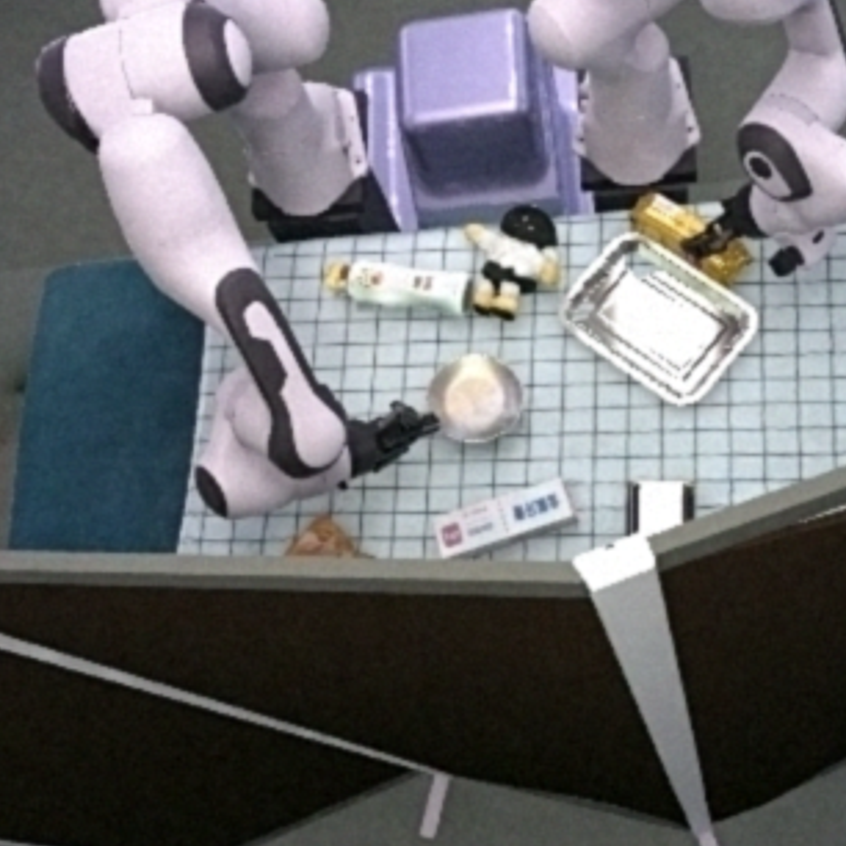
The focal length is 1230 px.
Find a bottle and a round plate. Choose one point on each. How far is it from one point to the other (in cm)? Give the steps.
Bottle: pixel (429, 297), depth ≈ 173.8 cm
Round plate: pixel (482, 410), depth ≈ 167.8 cm
Difference across the image ≈ 18.0 cm
Depth difference = 173.8 − 167.8 = 6.0 cm
Straight-line distance = √(difference across the image² + depth difference²) = √(18.0² + 6.0²) = 19.0 cm
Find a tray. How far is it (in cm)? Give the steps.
Pixel: (720, 322)
Edges: (587, 268), (727, 365)
Apparent size = √((727 − 587)² + (365 − 268)²) = 170 px
True size ≈ 24.8 cm
Distance = focal length × true size / apparent size = 1230 × 24.8 / 170 = 179.4 cm
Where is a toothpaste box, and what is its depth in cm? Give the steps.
Pixel: (499, 518)
Edges: (440, 541), (571, 499)
Apparent size = √((571 − 440)² + (541 − 499)²) = 138 px
True size ≈ 18.3 cm
Distance = focal length × true size / apparent size = 1230 × 18.3 / 138 = 163.1 cm
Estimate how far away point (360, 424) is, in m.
1.552
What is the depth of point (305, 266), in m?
1.838
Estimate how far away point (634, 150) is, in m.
1.726
